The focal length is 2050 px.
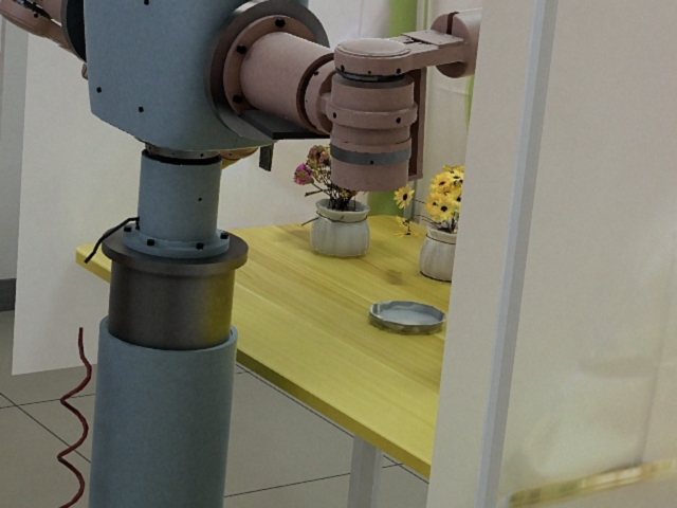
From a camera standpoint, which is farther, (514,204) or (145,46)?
(145,46)

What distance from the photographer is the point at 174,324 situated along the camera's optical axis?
99.62 inches

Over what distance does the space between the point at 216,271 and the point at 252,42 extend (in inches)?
12.82

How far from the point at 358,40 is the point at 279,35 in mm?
164

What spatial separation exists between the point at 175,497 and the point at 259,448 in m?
1.78

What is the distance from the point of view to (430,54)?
2194 millimetres

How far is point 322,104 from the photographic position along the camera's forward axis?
2220 mm

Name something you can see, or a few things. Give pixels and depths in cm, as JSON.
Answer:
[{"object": "blue saucer", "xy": [416, 313], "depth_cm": 295.1}, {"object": "flower pot", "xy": [349, 234], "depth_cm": 318.1}]

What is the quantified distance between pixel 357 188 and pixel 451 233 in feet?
3.11

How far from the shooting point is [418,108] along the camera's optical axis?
2228 mm

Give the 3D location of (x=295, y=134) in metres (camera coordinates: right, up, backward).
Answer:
(-0.048, 0.132, -2.271)

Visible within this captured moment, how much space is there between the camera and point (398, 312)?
2947 millimetres

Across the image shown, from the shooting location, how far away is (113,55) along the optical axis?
2476 millimetres

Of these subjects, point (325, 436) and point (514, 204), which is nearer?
point (514, 204)

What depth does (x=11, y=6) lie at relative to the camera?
276.6 cm

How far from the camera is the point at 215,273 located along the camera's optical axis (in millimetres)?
2516

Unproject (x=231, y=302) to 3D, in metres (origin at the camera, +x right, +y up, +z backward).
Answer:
(-0.136, -0.061, -2.587)

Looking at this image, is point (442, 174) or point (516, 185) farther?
point (442, 174)
